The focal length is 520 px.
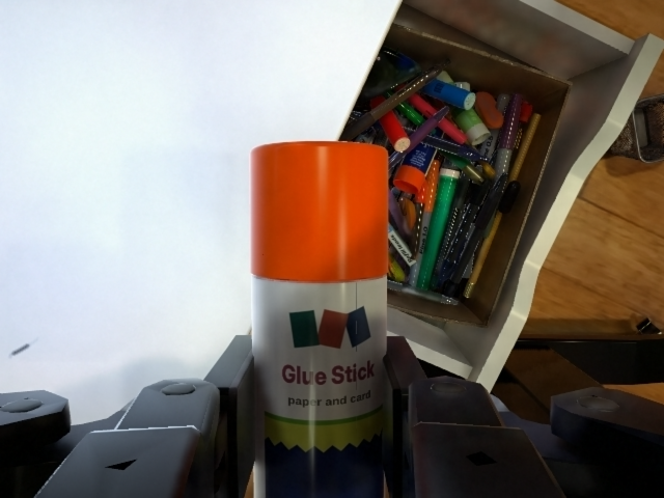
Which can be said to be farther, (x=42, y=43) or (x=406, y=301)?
(x=406, y=301)

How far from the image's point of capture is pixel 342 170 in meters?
0.091

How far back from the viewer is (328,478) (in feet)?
0.310

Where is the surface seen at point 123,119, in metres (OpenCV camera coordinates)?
(-0.063, -0.039, 0.157)

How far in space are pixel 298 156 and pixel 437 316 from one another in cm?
39.6

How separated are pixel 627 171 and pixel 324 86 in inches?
35.86

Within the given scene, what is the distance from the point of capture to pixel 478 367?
1.482 feet

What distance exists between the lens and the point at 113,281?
0.536 feet

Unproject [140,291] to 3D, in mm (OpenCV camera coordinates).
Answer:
(-61, 13, 164)

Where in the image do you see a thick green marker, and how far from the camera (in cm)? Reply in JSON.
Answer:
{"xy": [432, 243], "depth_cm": 50.8}

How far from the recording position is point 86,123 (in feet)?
0.515

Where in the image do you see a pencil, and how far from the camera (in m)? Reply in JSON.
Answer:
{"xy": [471, 281], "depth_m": 0.500}

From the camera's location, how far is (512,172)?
487mm

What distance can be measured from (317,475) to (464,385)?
1.38 inches

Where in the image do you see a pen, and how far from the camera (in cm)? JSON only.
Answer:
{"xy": [417, 293], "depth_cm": 48.5}

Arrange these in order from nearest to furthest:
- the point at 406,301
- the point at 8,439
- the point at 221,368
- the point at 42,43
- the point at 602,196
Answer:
the point at 8,439
the point at 221,368
the point at 42,43
the point at 406,301
the point at 602,196

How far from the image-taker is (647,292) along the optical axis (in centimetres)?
93.1

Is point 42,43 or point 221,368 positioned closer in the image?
point 221,368

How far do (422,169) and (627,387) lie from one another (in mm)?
734

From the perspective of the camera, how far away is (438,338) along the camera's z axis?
0.518 meters
